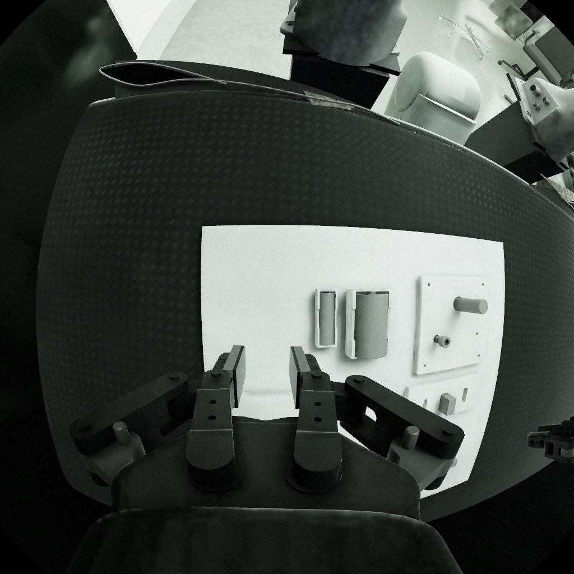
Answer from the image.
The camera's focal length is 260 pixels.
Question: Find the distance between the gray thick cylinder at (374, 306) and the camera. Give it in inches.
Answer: 8.6

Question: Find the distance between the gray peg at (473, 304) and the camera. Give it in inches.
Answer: 8.6

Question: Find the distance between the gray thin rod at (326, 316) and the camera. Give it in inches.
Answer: 9.2

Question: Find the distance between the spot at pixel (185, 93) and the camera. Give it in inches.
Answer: 9.5

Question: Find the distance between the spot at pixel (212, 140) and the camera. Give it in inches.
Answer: 9.7

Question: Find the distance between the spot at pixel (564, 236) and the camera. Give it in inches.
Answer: 11.5

